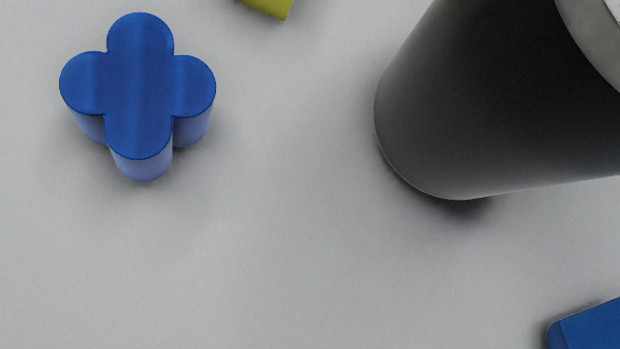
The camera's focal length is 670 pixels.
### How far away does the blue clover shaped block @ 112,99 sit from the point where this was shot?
184 mm

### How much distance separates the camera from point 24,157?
217 mm

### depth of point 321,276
229 mm

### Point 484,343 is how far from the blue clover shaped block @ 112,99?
150 mm

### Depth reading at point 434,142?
188 mm

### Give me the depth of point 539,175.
166 mm

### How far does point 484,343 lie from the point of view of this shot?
236 mm

